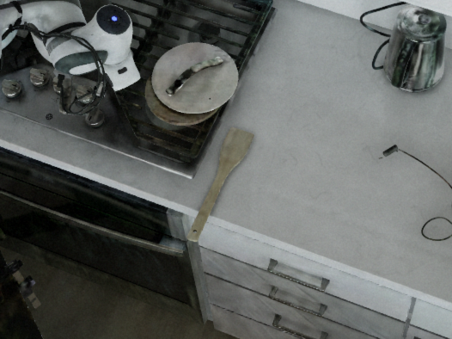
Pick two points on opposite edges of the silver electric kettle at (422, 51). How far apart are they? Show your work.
Actual span ≈ 13.7 cm
Edge pixels: (389, 41), (445, 58)
Apparent span = √((445 - 389)² + (58 - 41)²) = 59 px
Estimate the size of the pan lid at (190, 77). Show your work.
Actual span ≈ 19.9 cm
Edge pixels: (152, 77), (238, 77)
Apparent span = 238 - 152 = 86 px
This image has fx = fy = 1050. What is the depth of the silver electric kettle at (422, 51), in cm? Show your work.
Distance = focal length × actual span / apparent span = 1050 × 13.7 / 59 = 243.8 cm
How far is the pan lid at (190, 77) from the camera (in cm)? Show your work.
Distance = focal length × actual span / apparent span = 1050 × 19.9 / 86 = 243.0 cm
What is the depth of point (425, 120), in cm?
246.3
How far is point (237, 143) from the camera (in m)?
2.433
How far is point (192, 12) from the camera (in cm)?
265.3
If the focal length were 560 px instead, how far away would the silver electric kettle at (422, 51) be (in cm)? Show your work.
Distance = focal length × actual span / apparent span = 560 × 13.7 / 59 = 130.0 cm
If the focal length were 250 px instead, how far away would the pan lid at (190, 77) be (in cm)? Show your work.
Distance = focal length × actual span / apparent span = 250 × 19.9 / 86 = 57.8 cm
